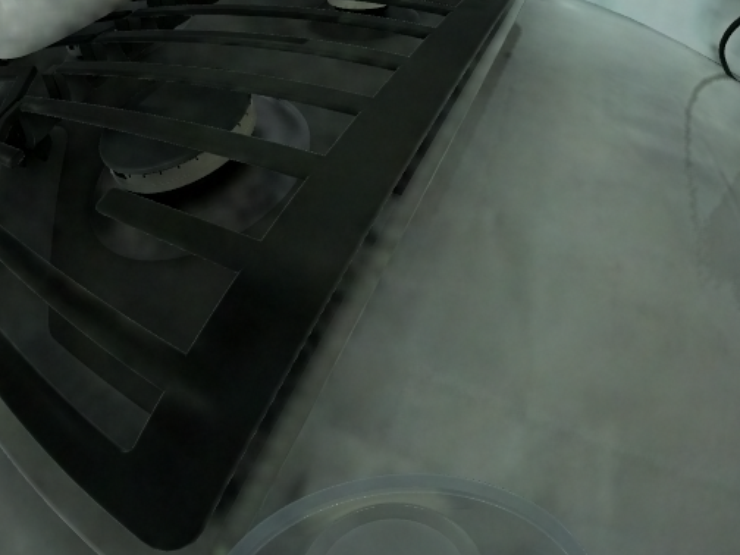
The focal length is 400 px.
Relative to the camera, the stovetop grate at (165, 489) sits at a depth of 2.7 inches.
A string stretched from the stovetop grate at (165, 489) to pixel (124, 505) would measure 0.5 inches.
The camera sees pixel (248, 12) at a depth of 7.3 inches.
